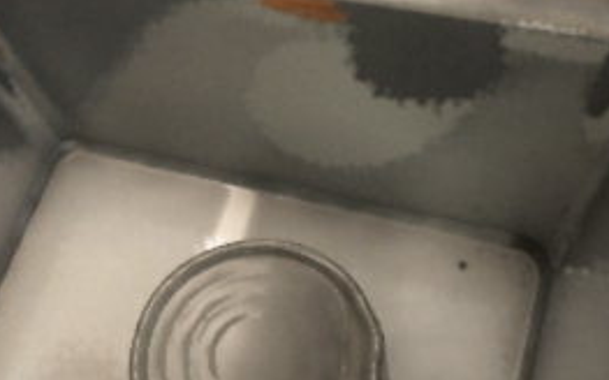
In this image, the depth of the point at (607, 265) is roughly 0.164 m.
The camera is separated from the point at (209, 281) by 0.152 m.
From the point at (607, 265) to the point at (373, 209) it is 0.069 m.
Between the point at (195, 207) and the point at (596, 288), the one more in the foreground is the point at (596, 288).
